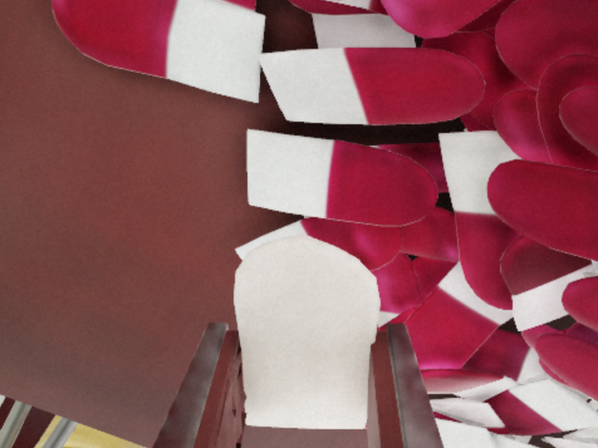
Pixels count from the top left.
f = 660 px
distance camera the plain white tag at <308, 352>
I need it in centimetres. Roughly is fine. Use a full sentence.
Relative to the camera, the plain white tag at <308, 352> sits at a depth of 11 cm.
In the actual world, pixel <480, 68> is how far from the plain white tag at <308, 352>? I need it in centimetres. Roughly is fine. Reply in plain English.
Straight-line distance, pixel <480, 68> to the plain white tag at <308, 352>: 8 cm.
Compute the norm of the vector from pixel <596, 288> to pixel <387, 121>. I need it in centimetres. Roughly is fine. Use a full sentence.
The vector from pixel <596, 288> to pixel <387, 121> has a length of 6 cm.
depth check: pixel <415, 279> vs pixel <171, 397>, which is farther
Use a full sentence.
Ranking pixel <415, 279> and pixel <171, 397> by depth, the farther comes out as pixel <171, 397>.
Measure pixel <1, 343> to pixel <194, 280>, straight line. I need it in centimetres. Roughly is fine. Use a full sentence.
The distance of pixel <1, 343> from pixel <194, 280> is about 10 cm.
